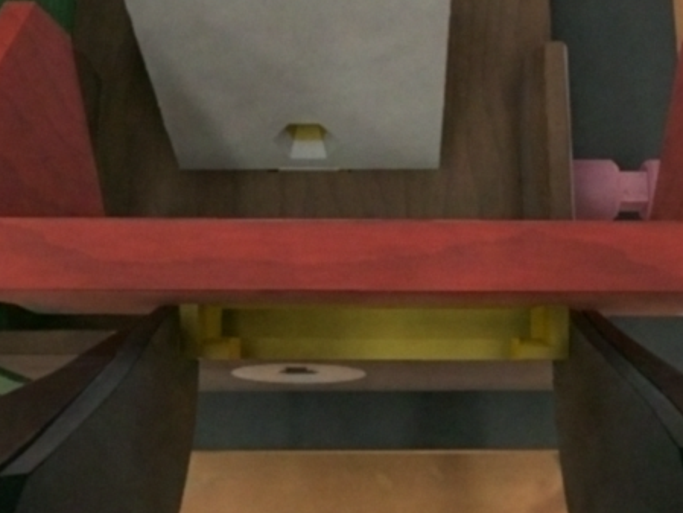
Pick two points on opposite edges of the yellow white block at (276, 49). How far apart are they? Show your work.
Actual size ≈ 5.2 cm
Edge pixels: (140, 49), (447, 51)
Size in pixels = √((447 - 140)² + (51 - 49)²) = 307 px
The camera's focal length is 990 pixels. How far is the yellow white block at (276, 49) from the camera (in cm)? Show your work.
Distance from the camera = focal length × actual size / size in pixels = 990 × 5.2 / 307 = 16.8 cm
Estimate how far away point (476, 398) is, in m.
0.20
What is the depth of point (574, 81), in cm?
22.1
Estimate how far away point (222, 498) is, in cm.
20.6
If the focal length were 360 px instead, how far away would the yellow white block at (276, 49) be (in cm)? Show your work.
Distance from the camera = focal length × actual size / size in pixels = 360 × 5.2 / 307 = 6.1 cm
